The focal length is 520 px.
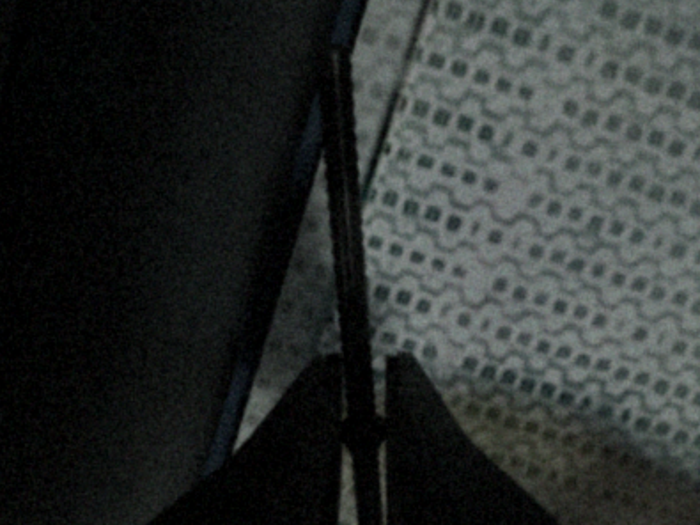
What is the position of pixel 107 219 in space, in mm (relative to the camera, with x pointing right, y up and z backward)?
(-41, 7, -92)

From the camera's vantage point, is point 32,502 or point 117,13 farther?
point 32,502

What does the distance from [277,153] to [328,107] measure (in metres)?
0.124

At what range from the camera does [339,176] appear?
0.257 ft

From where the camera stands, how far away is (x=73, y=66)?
0.232 feet

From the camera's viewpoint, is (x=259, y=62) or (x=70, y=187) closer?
(x=70, y=187)

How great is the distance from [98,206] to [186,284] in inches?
2.30

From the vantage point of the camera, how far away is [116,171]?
0.294 feet

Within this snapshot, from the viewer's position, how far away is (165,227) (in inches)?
4.63

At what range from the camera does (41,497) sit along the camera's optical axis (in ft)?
0.337

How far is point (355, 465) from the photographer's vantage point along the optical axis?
9.7 centimetres

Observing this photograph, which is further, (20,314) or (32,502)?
(32,502)

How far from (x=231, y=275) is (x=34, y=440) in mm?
100

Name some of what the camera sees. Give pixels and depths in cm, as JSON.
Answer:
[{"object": "dark threaded rod", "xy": [332, 91], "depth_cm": 7.4}]

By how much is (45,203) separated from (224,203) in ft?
0.259

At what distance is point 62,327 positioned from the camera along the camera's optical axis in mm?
90

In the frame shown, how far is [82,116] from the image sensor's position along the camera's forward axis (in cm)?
7.6

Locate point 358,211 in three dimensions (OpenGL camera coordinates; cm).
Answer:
(0.2, 0.8, -8.1)
